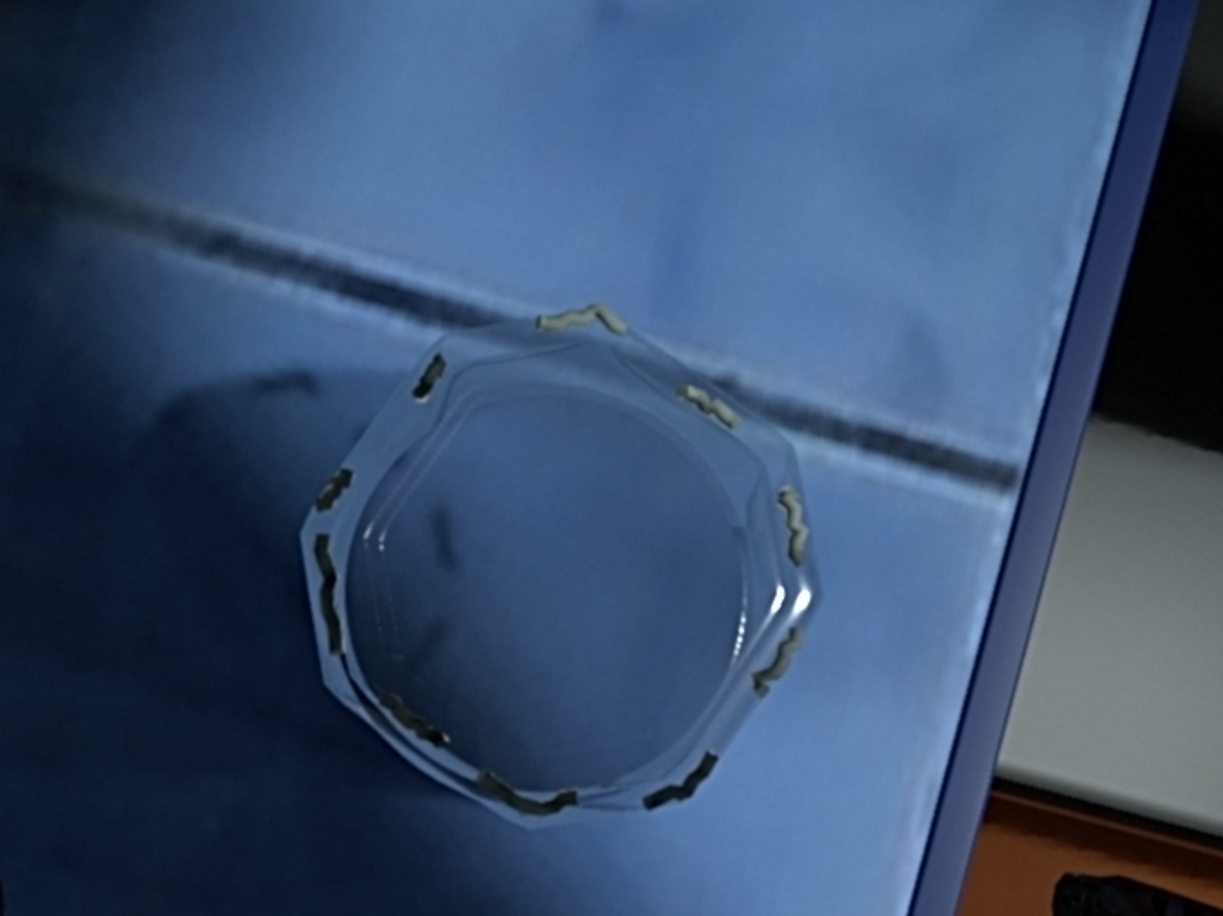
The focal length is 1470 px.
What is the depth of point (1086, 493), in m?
0.827
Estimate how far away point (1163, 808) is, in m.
0.813
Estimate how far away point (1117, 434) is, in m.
0.830
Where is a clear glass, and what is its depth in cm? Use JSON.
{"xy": [553, 507], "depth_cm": 18.8}
